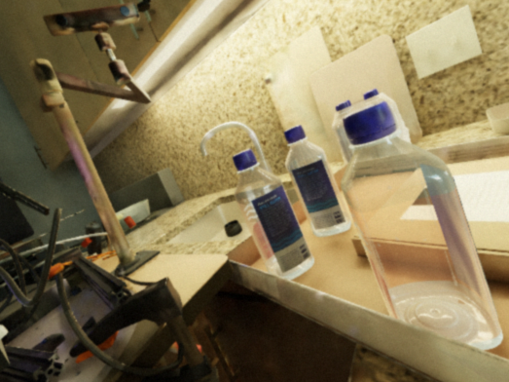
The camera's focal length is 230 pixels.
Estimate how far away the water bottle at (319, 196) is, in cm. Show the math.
Physical size ≈ 15.4 cm
Edges: (297, 141), (335, 233)
Apparent size = √((335 − 297)² + (233 − 141)²) = 100 px
Distance = focal length × physical size ÷ apparent size = 230 × 15.4 ÷ 100 = 35.4 cm
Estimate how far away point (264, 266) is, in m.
0.369
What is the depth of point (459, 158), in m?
0.403
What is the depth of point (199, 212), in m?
0.993
